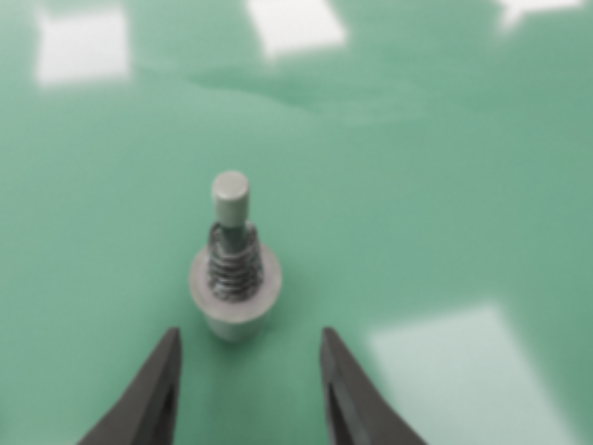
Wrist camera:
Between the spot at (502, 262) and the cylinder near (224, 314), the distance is 0.125 m.
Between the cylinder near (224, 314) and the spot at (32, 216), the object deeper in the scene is the spot at (32, 216).
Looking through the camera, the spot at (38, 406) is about 0.139 m away.
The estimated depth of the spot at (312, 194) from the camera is 0.197 m.
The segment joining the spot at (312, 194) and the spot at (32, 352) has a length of 0.131 m.
